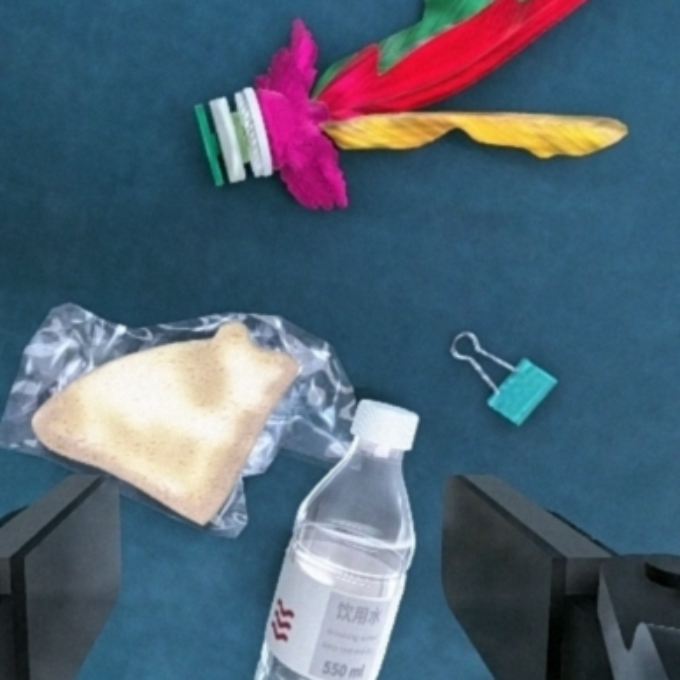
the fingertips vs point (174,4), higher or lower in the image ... lower
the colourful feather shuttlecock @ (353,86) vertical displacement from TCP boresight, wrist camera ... up by 0.15 metres
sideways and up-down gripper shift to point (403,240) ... right by 0.07 metres; up by 0.08 metres
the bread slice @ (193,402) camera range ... 0.31 metres
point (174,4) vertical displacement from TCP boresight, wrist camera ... up by 0.20 metres
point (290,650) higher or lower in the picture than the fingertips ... lower
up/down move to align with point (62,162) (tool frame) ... up by 0.12 metres
